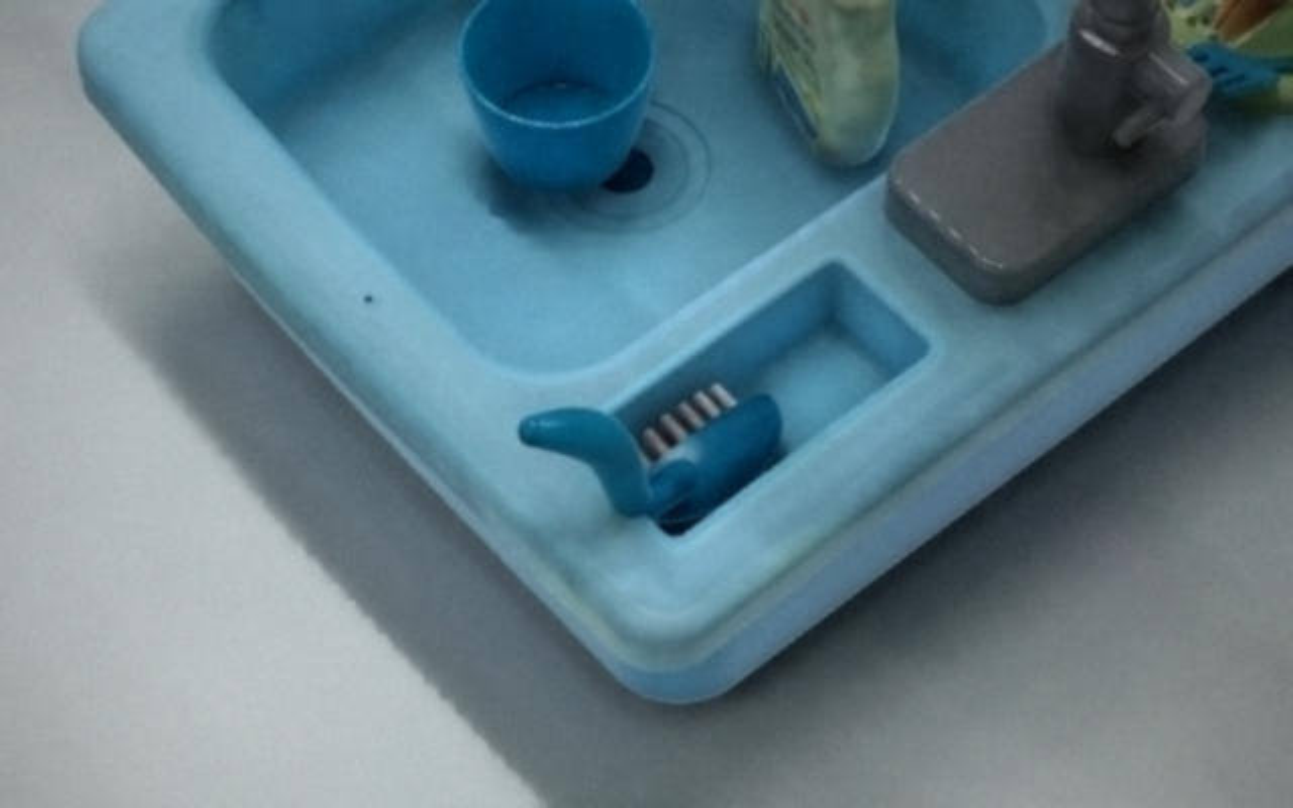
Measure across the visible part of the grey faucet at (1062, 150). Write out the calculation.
True size ≈ 8.5 cm
Endpoints: (931, 261), (1181, 51)
Size in pixels = √((1181 − 931)² + (261 − 51)²) = 326 px
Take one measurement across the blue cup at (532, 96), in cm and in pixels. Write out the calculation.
True size ≈ 5.3 cm
Endpoints: (468, 96), (650, 96)
Size in pixels = 650 − 468 = 182 px
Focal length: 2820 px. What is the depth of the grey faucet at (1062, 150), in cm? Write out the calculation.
Depth = focal length × true size ÷ size in pixels = 2820 × 8.5 ÷ 326 = 73.5 cm
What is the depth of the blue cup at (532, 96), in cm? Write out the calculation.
Depth = focal length × true size ÷ size in pixels = 2820 × 5.3 ÷ 182 = 82.1 cm
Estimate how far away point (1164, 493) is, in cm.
83.1
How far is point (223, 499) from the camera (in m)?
0.828
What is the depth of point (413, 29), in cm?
87.3
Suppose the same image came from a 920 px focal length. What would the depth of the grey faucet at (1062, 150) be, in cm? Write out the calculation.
Depth = focal length × true size ÷ size in pixels = 920 × 8.5 ÷ 326 = 24.0 cm
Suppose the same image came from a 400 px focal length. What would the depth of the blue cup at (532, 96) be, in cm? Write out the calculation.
Depth = focal length × true size ÷ size in pixels = 400 × 5.3 ÷ 182 = 11.6 cm
